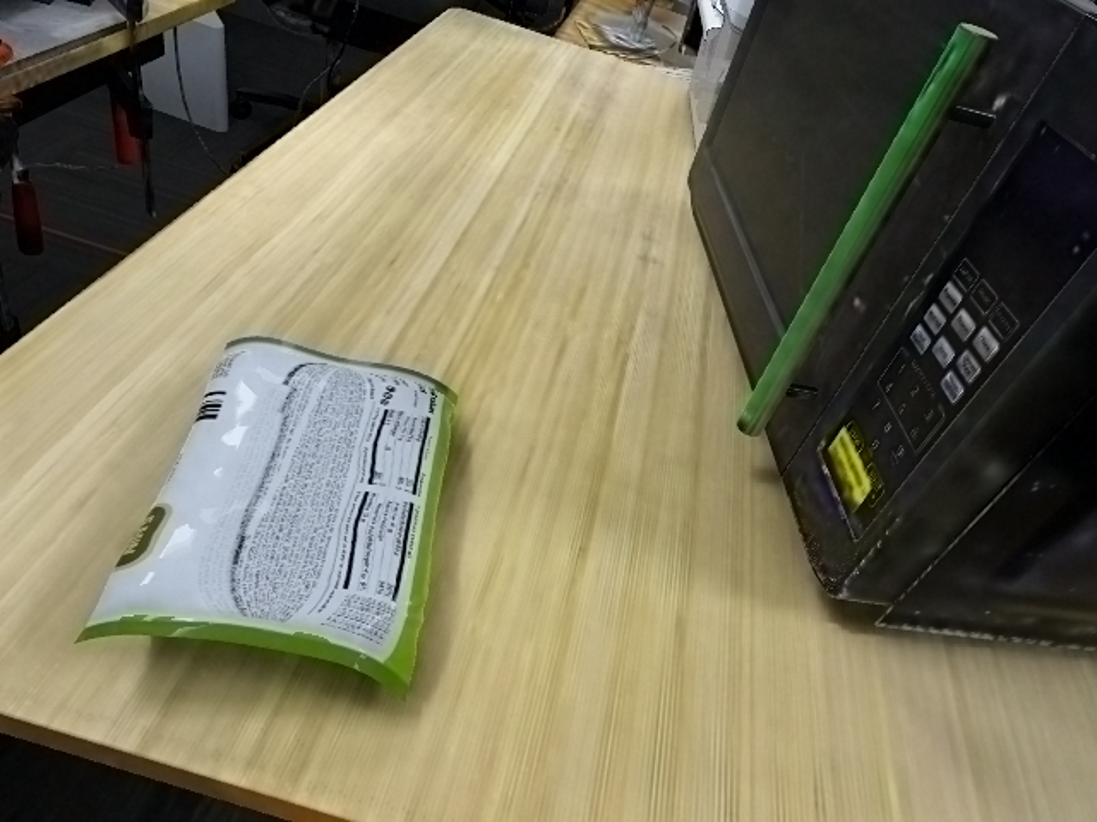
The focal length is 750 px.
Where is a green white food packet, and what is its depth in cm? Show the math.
Position in the image: (293, 452)
Edges: (161, 488), (433, 536)
Apparent size = sqrt((433 - 161)**2 + (536 - 488)**2) = 276 px
Physical size ~ 10.5 cm
Depth = focal length * physical size / apparent size = 750 * 10.5 / 276 = 28.5 cm
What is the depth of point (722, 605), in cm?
35.7
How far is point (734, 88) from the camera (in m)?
0.583
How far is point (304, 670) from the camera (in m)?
0.288
